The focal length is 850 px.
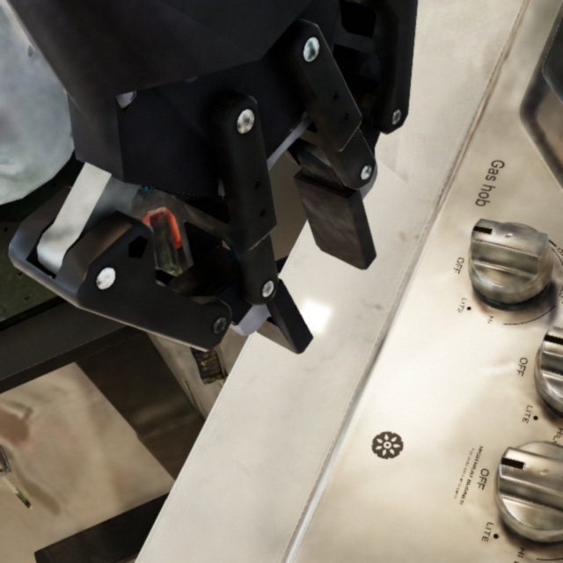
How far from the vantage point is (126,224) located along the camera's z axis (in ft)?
0.619

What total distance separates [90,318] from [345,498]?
0.339 metres

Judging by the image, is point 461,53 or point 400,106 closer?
point 400,106

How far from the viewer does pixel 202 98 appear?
0.193 metres

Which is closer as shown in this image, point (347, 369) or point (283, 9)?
point (283, 9)

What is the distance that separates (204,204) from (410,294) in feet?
0.836

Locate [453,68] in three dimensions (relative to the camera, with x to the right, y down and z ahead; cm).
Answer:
(11.1, -13.7, 54.7)

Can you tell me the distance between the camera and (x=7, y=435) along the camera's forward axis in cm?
150.7

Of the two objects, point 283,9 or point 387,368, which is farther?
point 387,368

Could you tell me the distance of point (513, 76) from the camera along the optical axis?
52.9cm

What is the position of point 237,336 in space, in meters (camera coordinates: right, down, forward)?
(-0.081, 0.100, 1.542)

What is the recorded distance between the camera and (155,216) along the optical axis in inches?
27.12

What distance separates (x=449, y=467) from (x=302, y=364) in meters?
0.096

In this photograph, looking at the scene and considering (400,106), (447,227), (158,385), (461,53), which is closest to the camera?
(400,106)

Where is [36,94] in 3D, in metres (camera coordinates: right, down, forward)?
(-0.192, -0.146, 0.666)

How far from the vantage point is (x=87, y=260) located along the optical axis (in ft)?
0.602

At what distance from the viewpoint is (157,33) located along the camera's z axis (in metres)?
0.161

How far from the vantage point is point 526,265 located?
16.57 inches

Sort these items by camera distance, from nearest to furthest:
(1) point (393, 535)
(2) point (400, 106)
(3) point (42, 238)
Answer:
(3) point (42, 238)
(2) point (400, 106)
(1) point (393, 535)

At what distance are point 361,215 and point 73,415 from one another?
1326 mm

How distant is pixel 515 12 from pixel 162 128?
1.447 ft

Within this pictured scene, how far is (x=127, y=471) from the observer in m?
1.441

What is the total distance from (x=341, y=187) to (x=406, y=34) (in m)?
0.048
